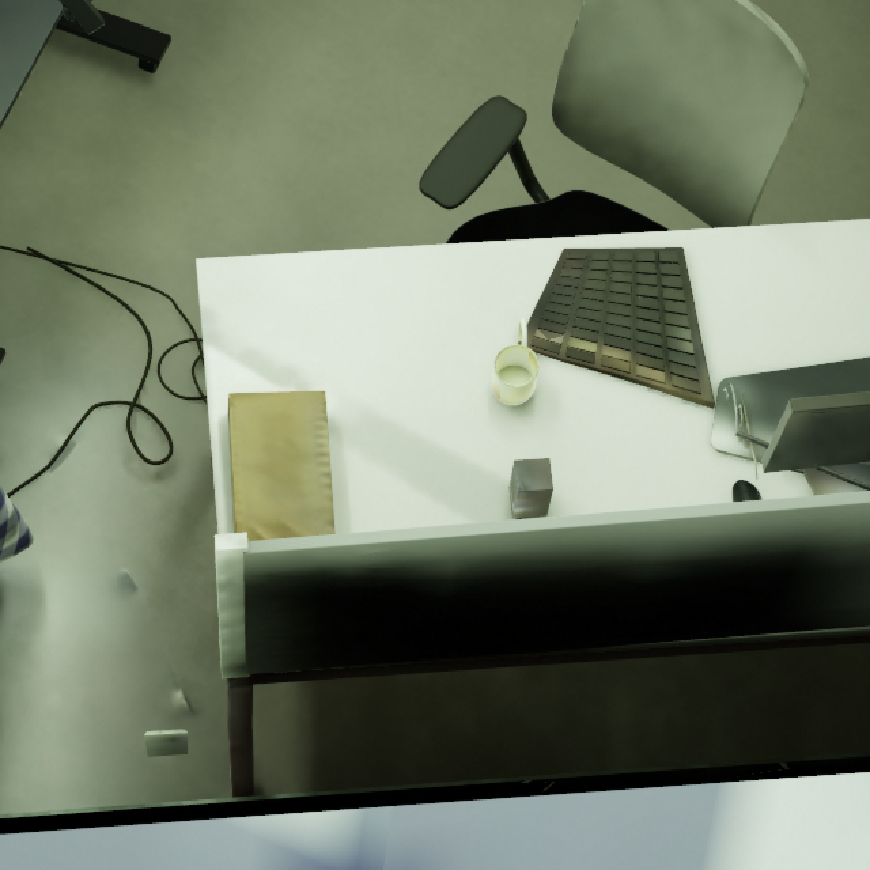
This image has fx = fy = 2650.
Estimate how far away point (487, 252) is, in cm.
469.9
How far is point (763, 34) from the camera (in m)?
4.53
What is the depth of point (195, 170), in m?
5.60
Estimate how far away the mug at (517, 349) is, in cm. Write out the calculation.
True size ≈ 15.2 cm
Endpoints: (511, 405), (522, 318)
Size in the image = √((522 − 511)² + (405 − 318)²) = 88 px
Distance = focal length × true size ÷ size in the image = 2650 × 15.2 ÷ 88 = 457.7 cm
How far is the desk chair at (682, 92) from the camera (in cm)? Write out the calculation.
True size ≈ 44.0 cm
Endpoints: (568, 42), (787, 138)
Size in the image = √((787 − 568)² + (138 − 42)²) = 239 px
Distance = focal length × true size ÷ size in the image = 2650 × 44.0 ÷ 239 = 487.9 cm
